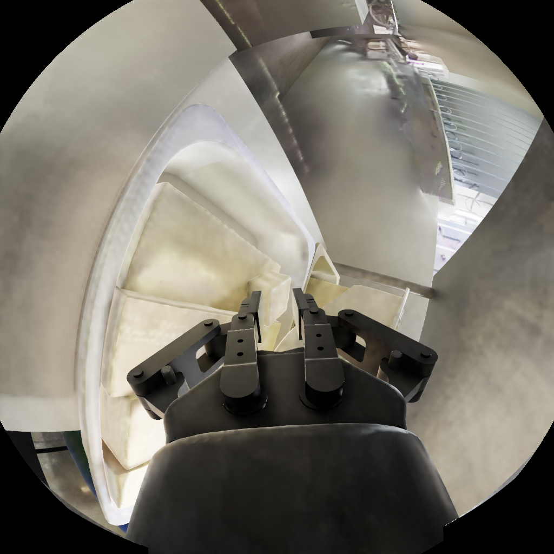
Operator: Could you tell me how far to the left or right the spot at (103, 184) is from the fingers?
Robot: left 15.4 centimetres
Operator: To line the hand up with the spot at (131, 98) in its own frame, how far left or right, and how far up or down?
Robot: left 13.8 centimetres, up 19.1 centimetres
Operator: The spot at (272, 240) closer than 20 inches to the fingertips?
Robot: yes
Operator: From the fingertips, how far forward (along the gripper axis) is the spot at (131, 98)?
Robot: 2.7 centimetres
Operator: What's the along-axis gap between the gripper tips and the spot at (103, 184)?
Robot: 1.6 centimetres
